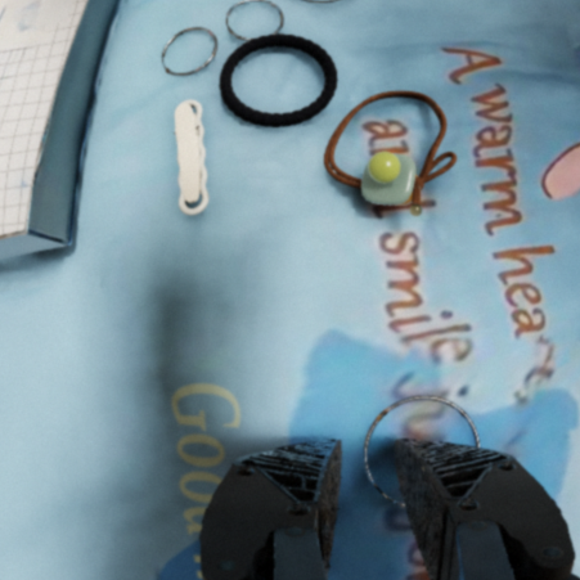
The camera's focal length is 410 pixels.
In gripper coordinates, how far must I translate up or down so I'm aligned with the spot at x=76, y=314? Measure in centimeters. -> up by 5.0 cm
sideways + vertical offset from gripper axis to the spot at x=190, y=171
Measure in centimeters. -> left by 7.5 cm, up by 11.2 cm
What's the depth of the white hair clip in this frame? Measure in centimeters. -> ~16.1 cm
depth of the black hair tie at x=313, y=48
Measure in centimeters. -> ~17.5 cm
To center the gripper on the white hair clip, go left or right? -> left
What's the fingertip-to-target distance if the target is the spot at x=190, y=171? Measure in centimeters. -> ~13.5 cm
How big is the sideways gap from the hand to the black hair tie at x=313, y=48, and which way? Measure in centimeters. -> left by 2.5 cm
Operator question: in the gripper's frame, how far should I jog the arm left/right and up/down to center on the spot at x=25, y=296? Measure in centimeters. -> left by 17.0 cm, up by 5.9 cm
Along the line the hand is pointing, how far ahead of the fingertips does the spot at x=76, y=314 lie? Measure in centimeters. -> ~1.1 cm
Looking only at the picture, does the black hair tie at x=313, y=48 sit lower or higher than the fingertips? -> higher
